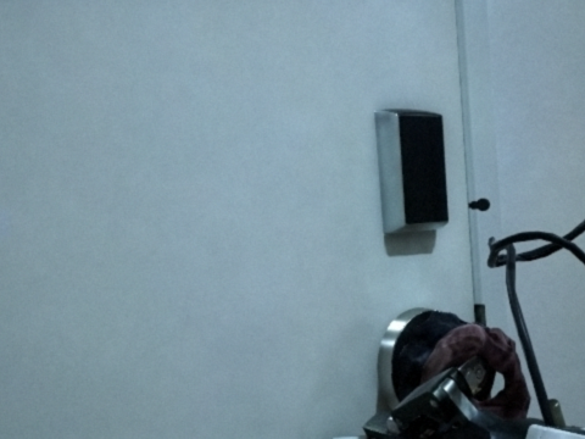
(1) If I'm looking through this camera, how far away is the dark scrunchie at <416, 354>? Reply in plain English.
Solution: The dark scrunchie at <416, 354> is at a depth of 62.6 cm.
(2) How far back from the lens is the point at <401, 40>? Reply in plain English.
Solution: The scene depth at the point at <401, 40> is 68.0 cm.
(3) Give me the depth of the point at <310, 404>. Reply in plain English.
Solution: In this image, the depth of the point at <310, 404> is roughly 61.3 cm.
